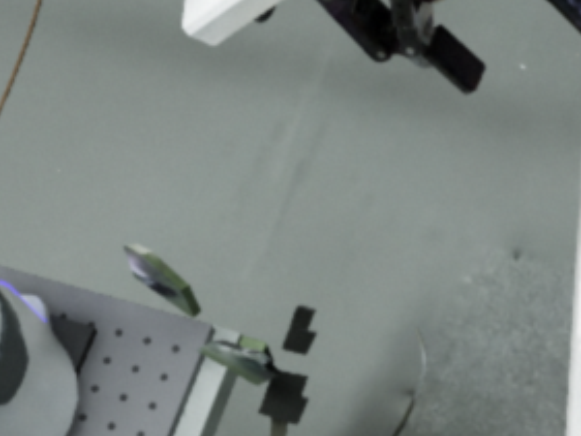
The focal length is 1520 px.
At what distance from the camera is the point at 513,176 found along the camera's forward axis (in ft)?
7.44

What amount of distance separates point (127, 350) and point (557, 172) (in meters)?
1.18

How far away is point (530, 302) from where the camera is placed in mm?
2169

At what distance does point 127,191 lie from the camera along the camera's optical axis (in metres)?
2.36

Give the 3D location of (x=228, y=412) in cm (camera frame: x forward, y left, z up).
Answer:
(216.0, 8.9, -27.7)

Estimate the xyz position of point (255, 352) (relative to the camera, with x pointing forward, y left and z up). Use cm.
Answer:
(116.5, 2.7, -10.3)

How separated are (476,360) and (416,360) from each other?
8.4cm

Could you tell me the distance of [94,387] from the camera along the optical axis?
120.8 centimetres

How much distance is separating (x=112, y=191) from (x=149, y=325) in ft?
3.79

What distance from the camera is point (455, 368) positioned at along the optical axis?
2139mm

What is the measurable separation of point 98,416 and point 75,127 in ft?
4.22

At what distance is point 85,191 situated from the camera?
237.3 cm

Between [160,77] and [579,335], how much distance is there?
1.70m

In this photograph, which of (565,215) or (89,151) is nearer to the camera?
(565,215)

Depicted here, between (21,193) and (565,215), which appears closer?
(565,215)

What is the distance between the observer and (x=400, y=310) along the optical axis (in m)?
2.19

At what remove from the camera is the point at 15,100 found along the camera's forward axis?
8.124ft

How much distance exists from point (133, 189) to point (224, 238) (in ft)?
0.58

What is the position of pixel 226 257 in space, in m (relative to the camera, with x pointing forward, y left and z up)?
(2.279, 0.096, -0.059)

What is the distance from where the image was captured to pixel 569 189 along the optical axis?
2.25 meters
